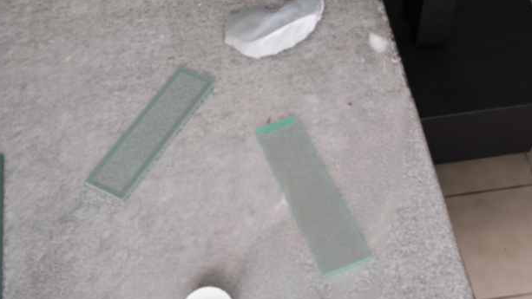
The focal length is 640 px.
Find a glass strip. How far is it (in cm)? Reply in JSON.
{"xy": [329, 240], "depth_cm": 77.4}
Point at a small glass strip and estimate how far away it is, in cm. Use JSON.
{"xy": [130, 155], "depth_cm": 84.9}
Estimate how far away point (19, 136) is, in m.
0.878
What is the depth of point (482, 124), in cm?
156.5
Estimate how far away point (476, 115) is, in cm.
153.1
